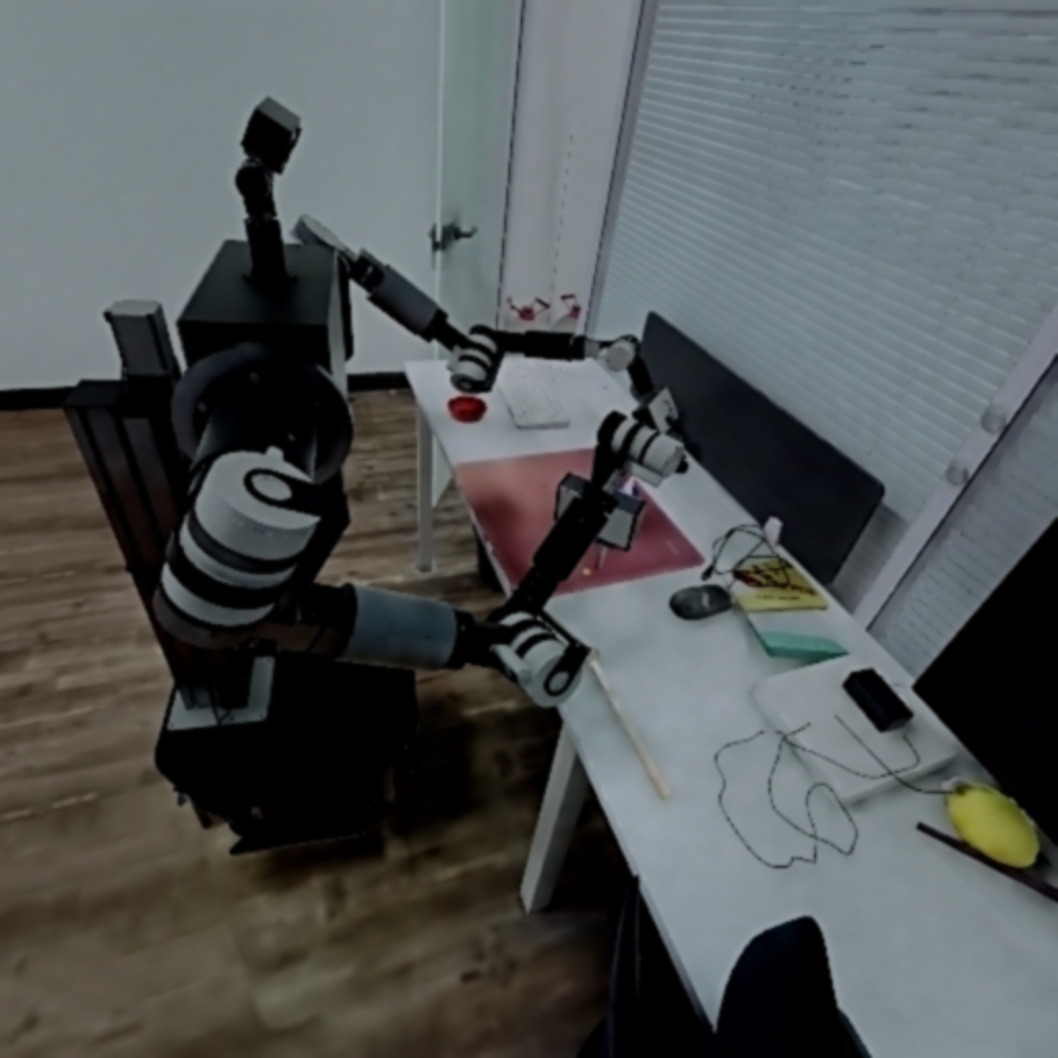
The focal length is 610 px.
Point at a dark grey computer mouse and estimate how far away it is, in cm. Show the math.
Location: (691, 606)
Endpoints: (669, 602), (735, 602)
Span in the image = 735 - 669 = 66 px
Real span ≈ 12.3 cm
Depth = focal length · real span / span in the image = 610 · 12.3 / 66 = 113.7 cm
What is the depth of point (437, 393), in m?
1.616
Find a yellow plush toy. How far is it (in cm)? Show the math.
Location: (1015, 839)
Endpoints: (973, 846), (1005, 795)
Span in the image = √((1005 - 973)² + (846 - 795)²) = 60 px
Real span ≈ 7.9 cm
Depth = focal length · real span / span in the image = 610 · 7.9 / 60 = 80.3 cm
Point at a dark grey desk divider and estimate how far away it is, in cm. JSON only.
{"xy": [751, 428], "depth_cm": 127.6}
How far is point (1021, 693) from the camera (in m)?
0.728
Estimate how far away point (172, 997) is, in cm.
116.9
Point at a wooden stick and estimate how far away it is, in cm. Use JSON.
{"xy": [623, 716], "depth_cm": 88.3}
